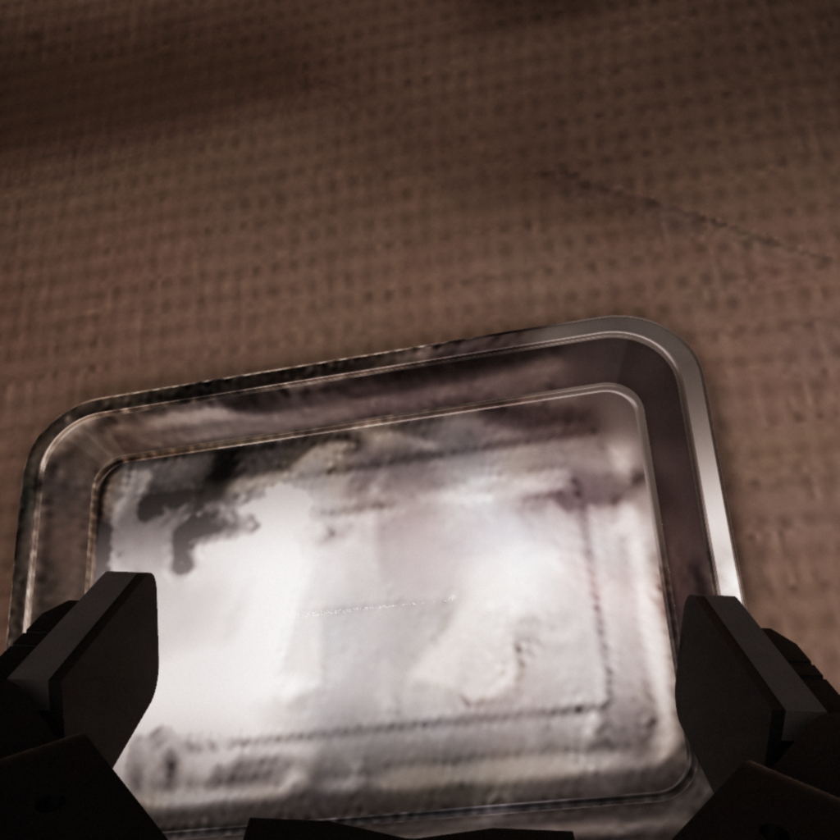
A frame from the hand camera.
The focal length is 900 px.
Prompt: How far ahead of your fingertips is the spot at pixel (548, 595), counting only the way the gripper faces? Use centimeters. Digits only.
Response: 14.1

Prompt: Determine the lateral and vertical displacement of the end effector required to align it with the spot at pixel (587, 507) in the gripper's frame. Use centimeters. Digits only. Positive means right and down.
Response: (5.6, 3.1)

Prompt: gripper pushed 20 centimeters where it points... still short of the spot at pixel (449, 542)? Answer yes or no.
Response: no

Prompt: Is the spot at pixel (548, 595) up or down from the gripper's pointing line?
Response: down

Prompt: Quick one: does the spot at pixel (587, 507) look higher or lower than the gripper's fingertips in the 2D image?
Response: higher

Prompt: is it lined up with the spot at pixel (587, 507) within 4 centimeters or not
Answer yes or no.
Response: no

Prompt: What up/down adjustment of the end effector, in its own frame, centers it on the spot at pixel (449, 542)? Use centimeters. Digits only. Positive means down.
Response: 4.5

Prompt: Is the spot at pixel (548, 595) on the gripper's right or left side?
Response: right

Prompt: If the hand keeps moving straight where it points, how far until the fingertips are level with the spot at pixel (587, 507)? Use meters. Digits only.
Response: 0.156

